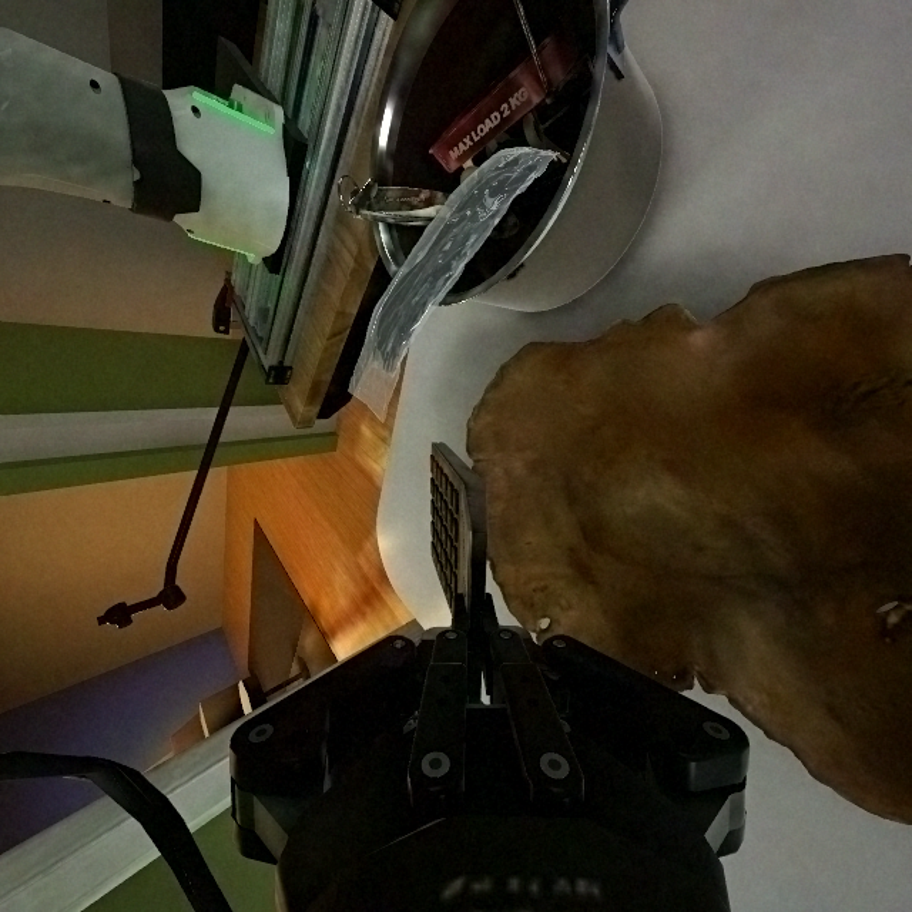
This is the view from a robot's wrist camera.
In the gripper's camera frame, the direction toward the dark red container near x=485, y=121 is up.
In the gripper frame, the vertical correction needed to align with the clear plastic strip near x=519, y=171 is 24.4cm up.
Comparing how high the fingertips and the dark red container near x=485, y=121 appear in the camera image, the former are lower.
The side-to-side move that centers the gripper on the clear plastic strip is 3.0cm to the right.
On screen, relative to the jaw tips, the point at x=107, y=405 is higher.
